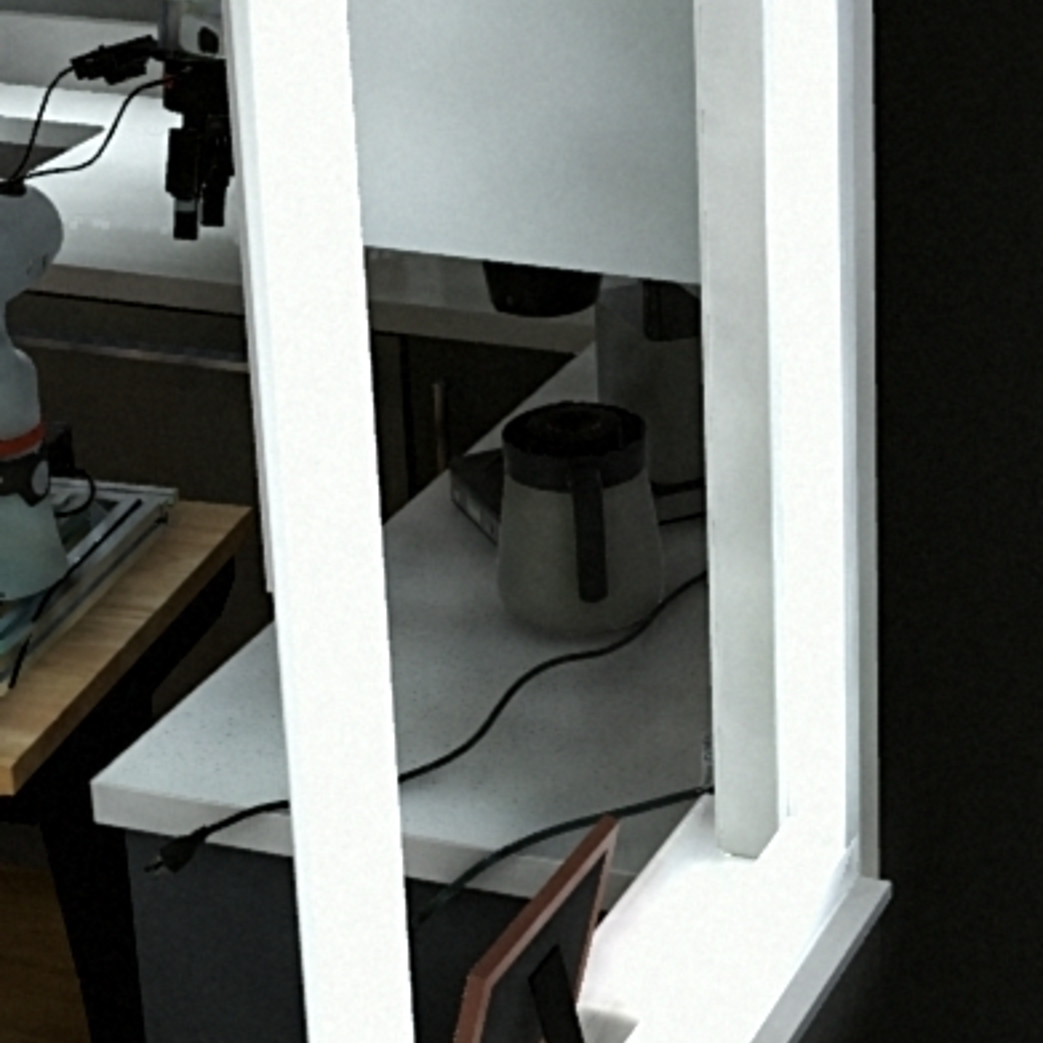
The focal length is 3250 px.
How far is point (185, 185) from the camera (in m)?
2.932
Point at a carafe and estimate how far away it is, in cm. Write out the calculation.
Pixel: (606, 534)
Edge pixels: (501, 517), (655, 517)
Apparent size = 655 - 501 = 154 px
True size ≈ 14.0 cm
Depth = focal length · true size / apparent size = 3250 · 14.0 / 154 = 295.5 cm
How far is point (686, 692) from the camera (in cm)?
285.4
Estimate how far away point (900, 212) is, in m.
2.134
